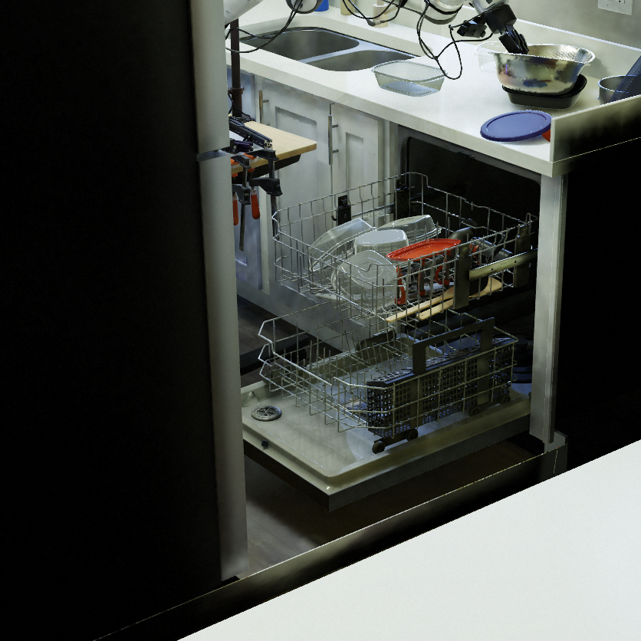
What is the distance between the camera and point x=23, y=451, in cm?
The z-distance from the camera to point x=23, y=451 is 315 centimetres.
What is the distance between the camera and the dish rack at x=366, y=343, in cm?
The z-distance from the camera to the dish rack at x=366, y=343 is 446 centimetres.
What is the distance between the camera and the cutlery basket at x=486, y=345, in cm?
The z-distance from the camera to the cutlery basket at x=486, y=345 is 404 centimetres.
What is the distance between the camera and point x=415, y=121, in cm?
The z-distance from the camera to point x=415, y=121 is 419 centimetres.
What is the distance between the camera and the clear container at x=412, y=71, in cm?
The z-distance from the camera to the clear container at x=412, y=71 is 448 centimetres.
